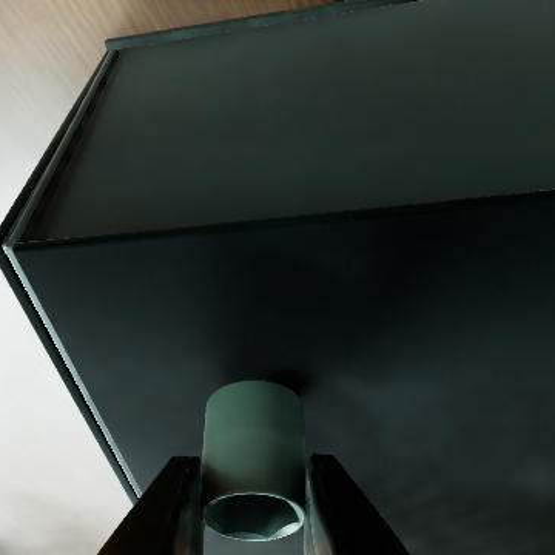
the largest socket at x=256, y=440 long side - 24 millimeters
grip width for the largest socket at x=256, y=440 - 15 millimeters
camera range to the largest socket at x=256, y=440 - 92 millimeters
